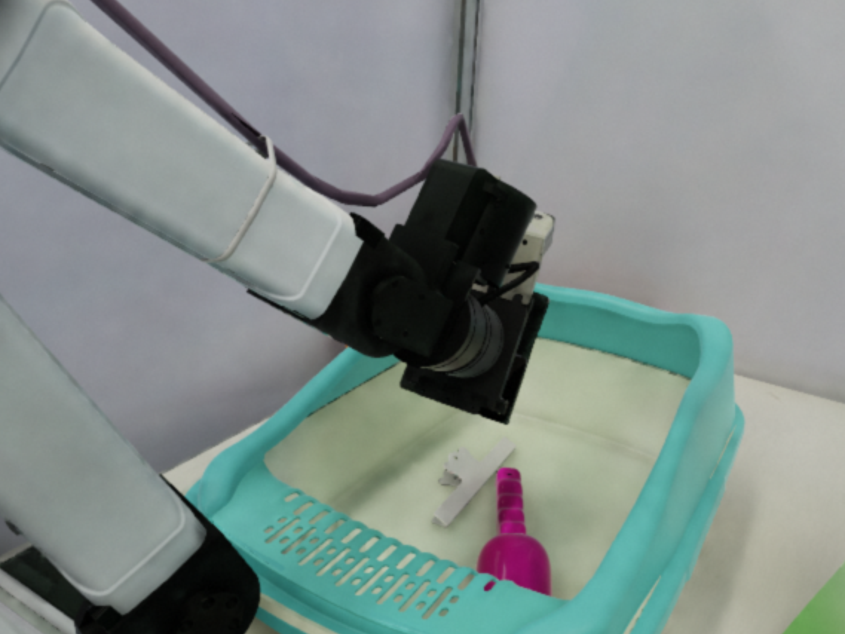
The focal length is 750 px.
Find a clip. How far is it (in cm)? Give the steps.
Position in the image: (458, 472)
Opposite edges: (448, 461), (480, 489)
Size in pixels = √((480 − 448)² + (489 − 461)²) = 43 px
Actual size ≈ 4.0 cm
Distance = focal length × actual size / size in pixels = 750 × 4.0 / 43 = 69.8 cm
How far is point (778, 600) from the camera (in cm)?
59.6
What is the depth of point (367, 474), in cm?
71.2
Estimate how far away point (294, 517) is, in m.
0.49
